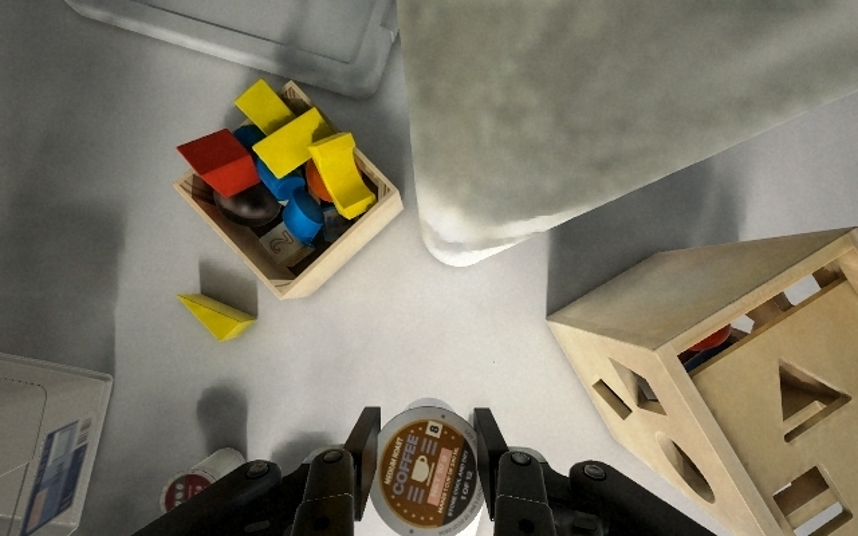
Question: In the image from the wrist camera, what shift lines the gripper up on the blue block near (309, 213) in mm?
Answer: left: 102, up: 125

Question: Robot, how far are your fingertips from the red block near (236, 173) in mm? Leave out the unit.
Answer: 232

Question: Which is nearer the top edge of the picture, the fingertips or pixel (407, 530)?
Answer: the fingertips

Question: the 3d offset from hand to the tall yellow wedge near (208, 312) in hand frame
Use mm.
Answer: left: 201, up: 38, forward: 133

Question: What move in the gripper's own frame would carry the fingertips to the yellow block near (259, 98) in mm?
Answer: left: 133, up: 210, forward: 86

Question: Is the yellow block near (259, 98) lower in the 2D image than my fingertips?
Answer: no

